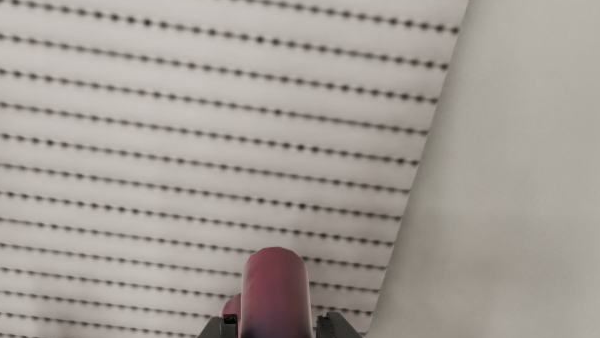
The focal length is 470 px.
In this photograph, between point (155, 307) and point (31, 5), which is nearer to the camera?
point (31, 5)

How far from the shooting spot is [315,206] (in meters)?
0.144

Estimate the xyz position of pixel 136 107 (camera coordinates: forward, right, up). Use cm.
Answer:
(12.6, -4.4, 1.7)

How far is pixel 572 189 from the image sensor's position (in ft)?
0.497

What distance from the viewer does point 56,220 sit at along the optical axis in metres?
0.139

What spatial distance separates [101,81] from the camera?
0.122 meters

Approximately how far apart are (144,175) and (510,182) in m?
0.110

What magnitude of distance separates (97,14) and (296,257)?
0.078m

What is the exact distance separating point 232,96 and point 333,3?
0.035 m

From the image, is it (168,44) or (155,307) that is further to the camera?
(155,307)

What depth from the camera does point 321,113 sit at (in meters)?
0.130

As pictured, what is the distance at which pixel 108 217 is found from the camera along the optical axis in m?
0.140

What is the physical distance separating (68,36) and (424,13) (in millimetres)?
90

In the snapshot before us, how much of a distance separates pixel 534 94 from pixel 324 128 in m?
0.059

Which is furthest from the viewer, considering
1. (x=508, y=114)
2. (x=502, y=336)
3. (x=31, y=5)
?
(x=502, y=336)

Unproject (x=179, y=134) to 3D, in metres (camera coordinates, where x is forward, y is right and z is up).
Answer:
(0.130, -0.034, 0.010)

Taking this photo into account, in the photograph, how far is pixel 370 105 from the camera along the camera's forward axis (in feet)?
0.427

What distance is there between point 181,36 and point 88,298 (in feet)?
0.304

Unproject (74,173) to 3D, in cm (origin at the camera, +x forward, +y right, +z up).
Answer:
(13.4, -6.6, -0.1)

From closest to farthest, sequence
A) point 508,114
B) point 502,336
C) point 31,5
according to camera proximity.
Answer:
point 31,5 → point 508,114 → point 502,336

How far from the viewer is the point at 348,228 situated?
5.79 inches

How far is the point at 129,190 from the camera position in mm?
136
